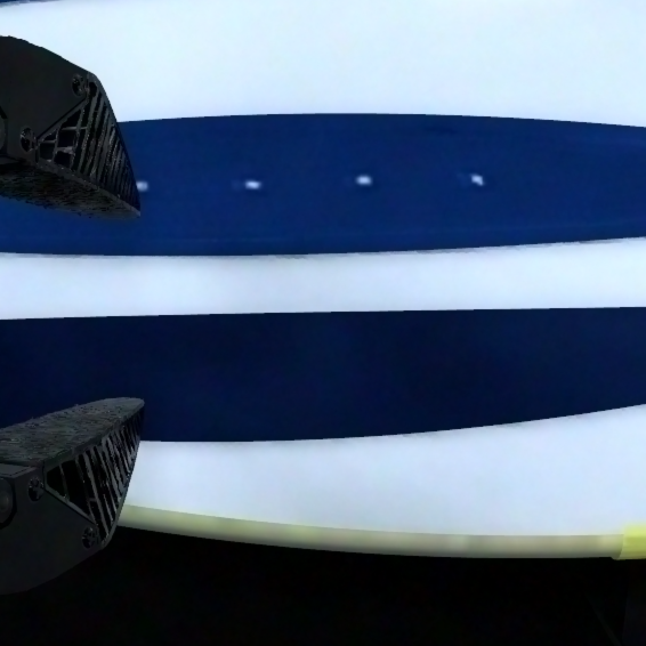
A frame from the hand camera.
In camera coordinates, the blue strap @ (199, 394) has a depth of 228 millimetres.
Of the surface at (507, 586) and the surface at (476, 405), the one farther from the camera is the surface at (507, 586).
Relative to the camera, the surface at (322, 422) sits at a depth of 226 millimetres.
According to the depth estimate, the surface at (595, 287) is 221 millimetres from the camera.
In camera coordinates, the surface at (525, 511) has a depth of 224 millimetres.
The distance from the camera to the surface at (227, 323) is 227 millimetres.
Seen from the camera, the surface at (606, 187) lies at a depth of 216 millimetres.
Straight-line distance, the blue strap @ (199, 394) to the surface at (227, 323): 25 millimetres.
